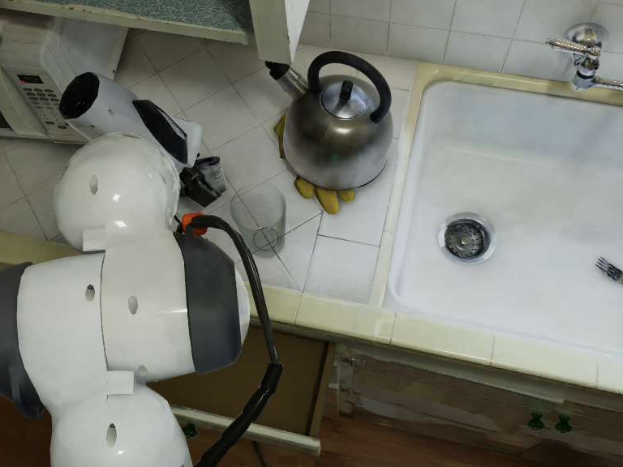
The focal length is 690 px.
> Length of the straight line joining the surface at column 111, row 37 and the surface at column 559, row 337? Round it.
38 inches.
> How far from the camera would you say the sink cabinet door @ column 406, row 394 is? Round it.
56 inches.
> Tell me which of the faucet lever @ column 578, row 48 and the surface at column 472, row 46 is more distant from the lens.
The surface at column 472, row 46.
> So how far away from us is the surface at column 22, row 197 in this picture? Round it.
49 inches.
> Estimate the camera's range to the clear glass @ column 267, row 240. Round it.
43 inches.
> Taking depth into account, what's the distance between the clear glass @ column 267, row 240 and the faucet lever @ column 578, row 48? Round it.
23 inches.
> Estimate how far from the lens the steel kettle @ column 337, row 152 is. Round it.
44 inches.
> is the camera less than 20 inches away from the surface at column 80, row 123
No.
